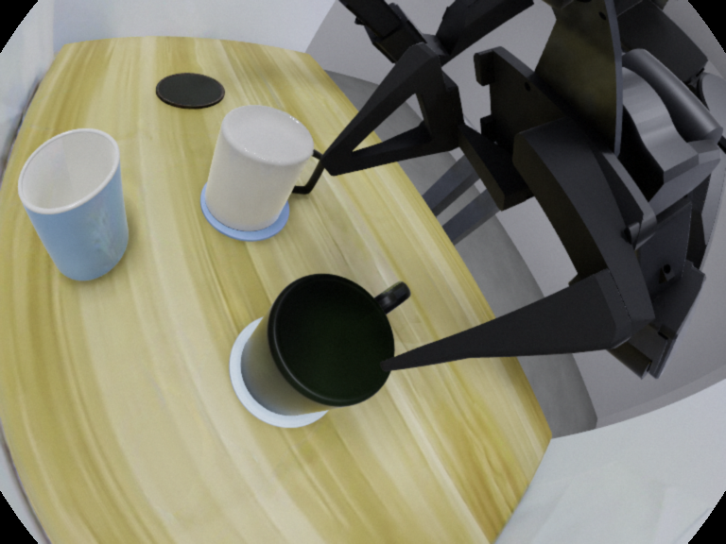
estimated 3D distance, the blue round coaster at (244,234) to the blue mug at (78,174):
172mm
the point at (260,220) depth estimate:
262mm
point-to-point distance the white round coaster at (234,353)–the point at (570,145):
241mm
